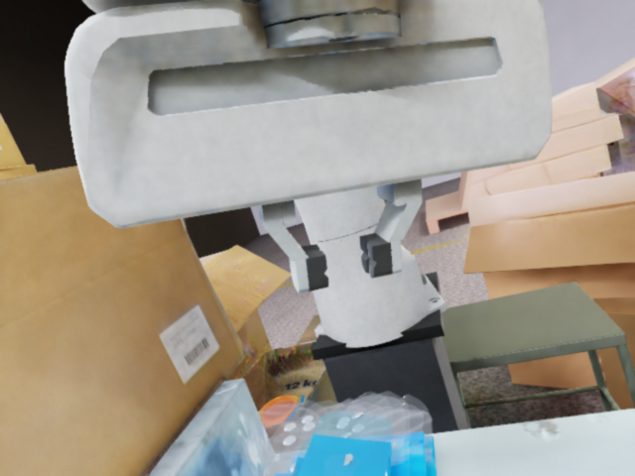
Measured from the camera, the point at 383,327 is 54.0 cm away.
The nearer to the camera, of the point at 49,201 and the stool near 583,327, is the point at 49,201.
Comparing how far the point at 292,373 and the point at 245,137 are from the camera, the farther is the point at 292,373.
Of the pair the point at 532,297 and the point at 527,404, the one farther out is the point at 527,404.
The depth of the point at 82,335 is 28.7 cm.
